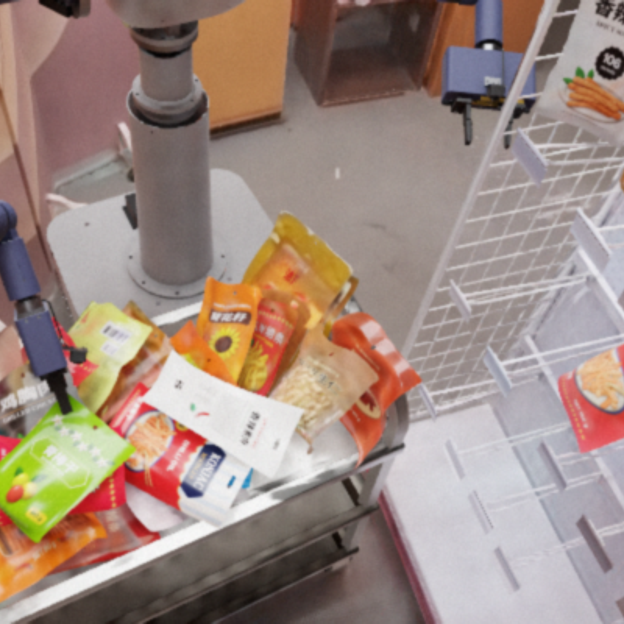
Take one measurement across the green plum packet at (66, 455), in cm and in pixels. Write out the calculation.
Actual size ≈ 18.2 cm
Edge pixels: (9, 516), (101, 420)
Size in pixels = √((101 - 9)² + (516 - 420)²) = 133 px
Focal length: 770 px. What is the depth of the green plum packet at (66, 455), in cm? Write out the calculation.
Depth = focal length · actual size / size in pixels = 770 · 18.2 / 133 = 105.4 cm
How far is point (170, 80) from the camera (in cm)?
143.0
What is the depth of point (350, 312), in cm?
128.0
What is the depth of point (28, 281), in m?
1.088
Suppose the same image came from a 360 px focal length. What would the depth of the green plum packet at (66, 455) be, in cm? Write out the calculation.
Depth = focal length · actual size / size in pixels = 360 · 18.2 / 133 = 49.3 cm
